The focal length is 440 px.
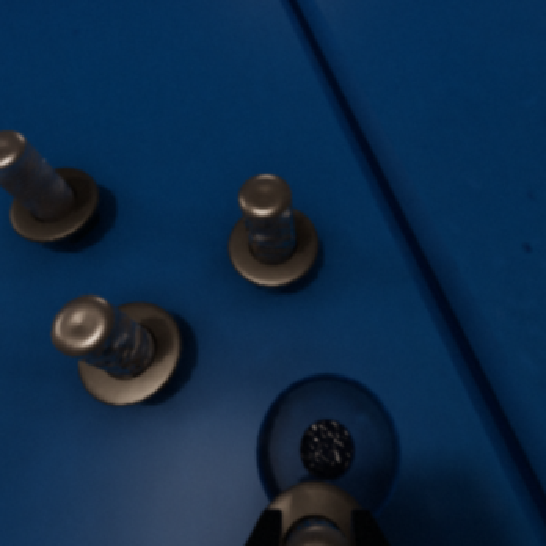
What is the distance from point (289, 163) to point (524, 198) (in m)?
0.100

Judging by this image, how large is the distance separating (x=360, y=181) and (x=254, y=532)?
0.430 ft

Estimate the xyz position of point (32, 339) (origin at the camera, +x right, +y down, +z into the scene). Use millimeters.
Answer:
(-84, 21, 170)

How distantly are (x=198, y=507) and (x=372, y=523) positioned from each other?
0.067 meters

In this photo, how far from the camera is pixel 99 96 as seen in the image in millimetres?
210

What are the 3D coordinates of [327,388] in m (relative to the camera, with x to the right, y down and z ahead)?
(0.022, 0.040, 0.168)

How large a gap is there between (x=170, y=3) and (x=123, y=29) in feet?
0.097

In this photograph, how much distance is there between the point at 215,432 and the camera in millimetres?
153

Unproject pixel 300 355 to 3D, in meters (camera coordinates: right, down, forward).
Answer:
(0.011, 0.026, 0.159)

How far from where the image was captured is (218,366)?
160 mm

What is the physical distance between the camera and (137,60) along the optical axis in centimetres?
21.7

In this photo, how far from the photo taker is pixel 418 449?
5.72 inches

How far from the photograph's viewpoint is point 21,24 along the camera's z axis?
0.232m

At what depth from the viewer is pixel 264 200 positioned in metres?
0.128

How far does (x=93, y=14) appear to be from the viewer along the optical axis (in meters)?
0.231

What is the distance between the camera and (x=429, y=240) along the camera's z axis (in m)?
0.173

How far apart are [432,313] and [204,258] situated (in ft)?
0.290
